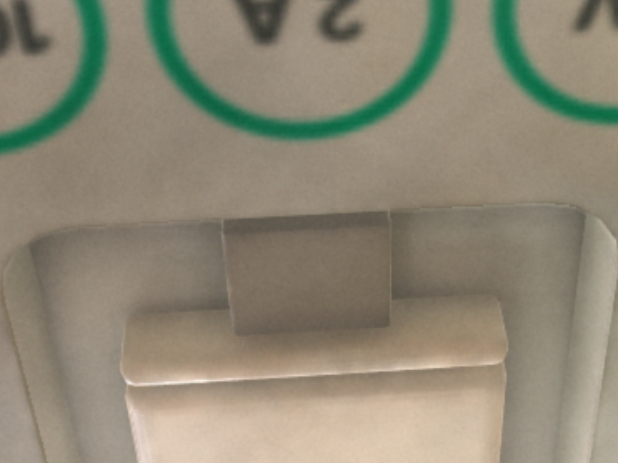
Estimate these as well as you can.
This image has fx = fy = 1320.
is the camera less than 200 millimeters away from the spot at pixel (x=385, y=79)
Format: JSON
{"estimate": true}
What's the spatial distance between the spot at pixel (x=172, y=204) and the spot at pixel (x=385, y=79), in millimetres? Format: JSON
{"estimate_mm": 22}
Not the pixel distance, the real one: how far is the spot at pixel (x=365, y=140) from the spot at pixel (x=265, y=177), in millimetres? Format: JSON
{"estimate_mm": 9}
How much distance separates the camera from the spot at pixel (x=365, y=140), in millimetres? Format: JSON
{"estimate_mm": 112}
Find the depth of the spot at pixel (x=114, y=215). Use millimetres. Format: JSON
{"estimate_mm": 116}
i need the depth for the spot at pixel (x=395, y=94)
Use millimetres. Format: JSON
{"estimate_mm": 109}
